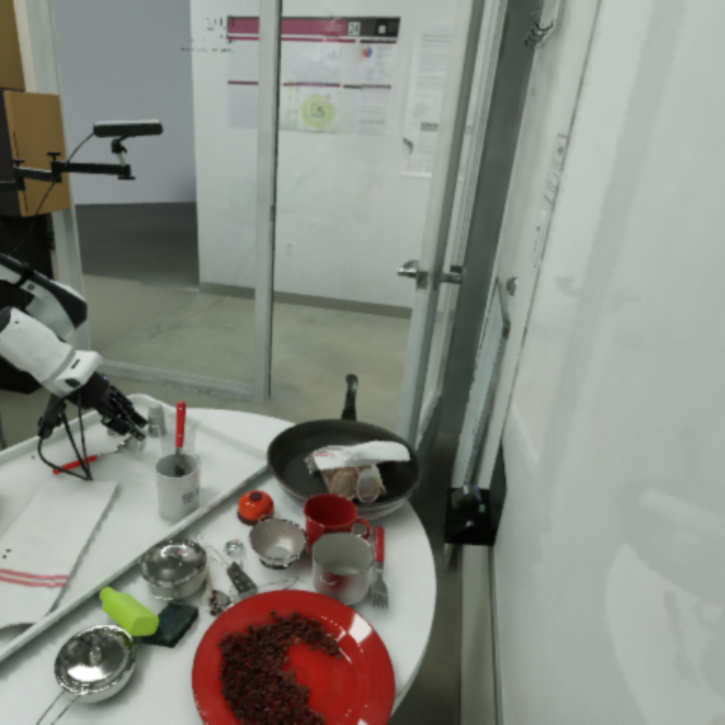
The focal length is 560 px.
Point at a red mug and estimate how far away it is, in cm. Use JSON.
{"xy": [340, 509], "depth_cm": 96.7}
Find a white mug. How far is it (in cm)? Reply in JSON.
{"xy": [168, 496], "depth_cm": 97.2}
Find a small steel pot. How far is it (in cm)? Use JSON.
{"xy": [175, 591], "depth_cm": 83.1}
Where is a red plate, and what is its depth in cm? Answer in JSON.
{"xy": [361, 681], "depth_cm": 72.1}
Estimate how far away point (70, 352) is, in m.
1.031
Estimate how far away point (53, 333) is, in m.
1.072
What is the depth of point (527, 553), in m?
0.851
